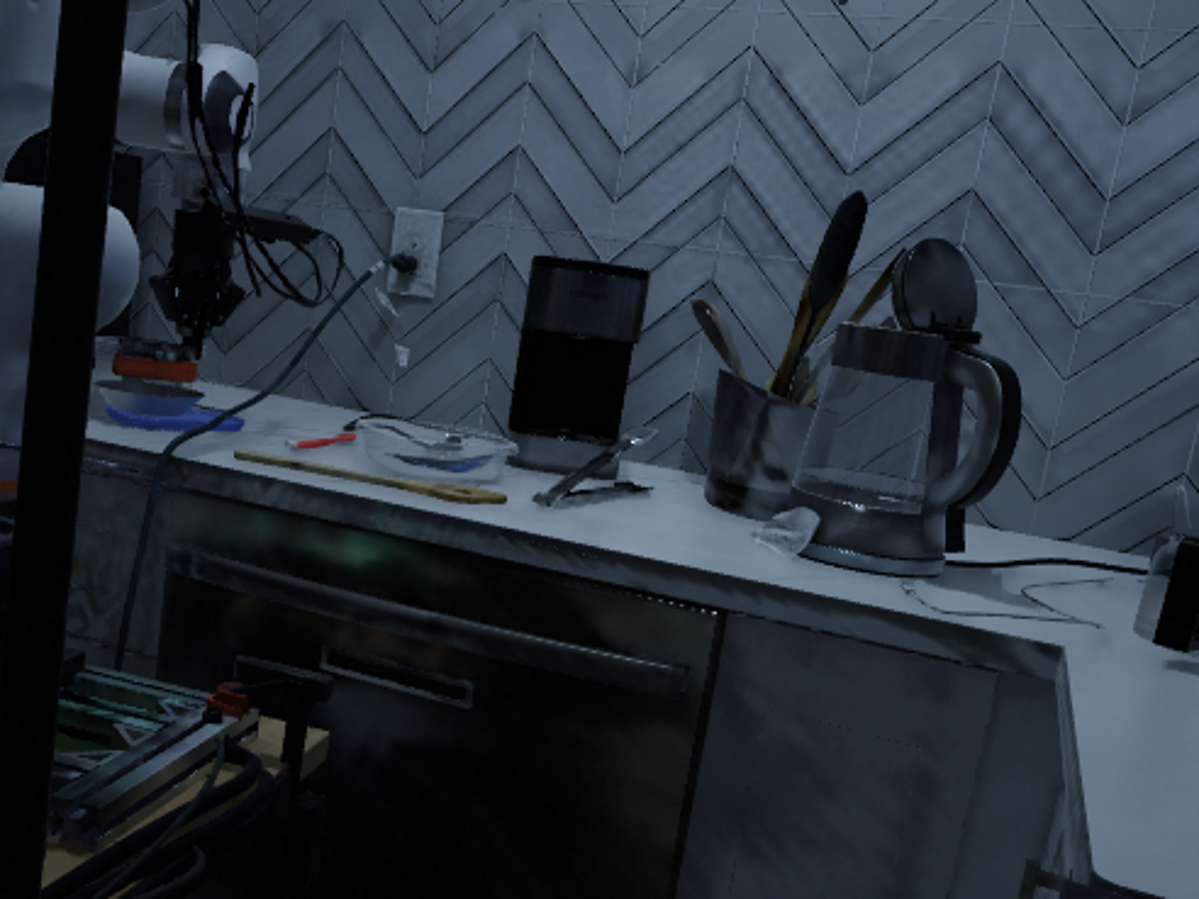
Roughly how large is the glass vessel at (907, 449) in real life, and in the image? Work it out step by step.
True span ≈ 29.6 cm
Edge pixels: (878, 554), (963, 256)
Apparent span = sqrt((963 - 878)^2 + (554 - 256)^2) = 310 px
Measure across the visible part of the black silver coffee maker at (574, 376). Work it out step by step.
True span ≈ 25.5 cm
Edge pixels: (561, 474), (591, 261)
Apparent span = sqrt((591 - 561)^2 + (474 - 261)^2) = 215 px
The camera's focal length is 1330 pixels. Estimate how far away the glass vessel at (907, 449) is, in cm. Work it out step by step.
Distance from the camera = focal length * true span / apparent span = 1330 * 29.6 / 310 = 127.0 cm
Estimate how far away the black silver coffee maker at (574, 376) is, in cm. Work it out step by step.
Distance from the camera = focal length * true span / apparent span = 1330 * 25.5 / 215 = 157.7 cm
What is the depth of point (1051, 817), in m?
1.119
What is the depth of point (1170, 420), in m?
1.566
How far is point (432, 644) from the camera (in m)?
1.324
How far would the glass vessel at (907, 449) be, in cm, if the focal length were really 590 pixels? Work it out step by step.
Distance from the camera = focal length * true span / apparent span = 590 * 29.6 / 310 = 56.3 cm
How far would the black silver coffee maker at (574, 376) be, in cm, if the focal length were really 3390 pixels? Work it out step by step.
Distance from the camera = focal length * true span / apparent span = 3390 * 25.5 / 215 = 402.1 cm
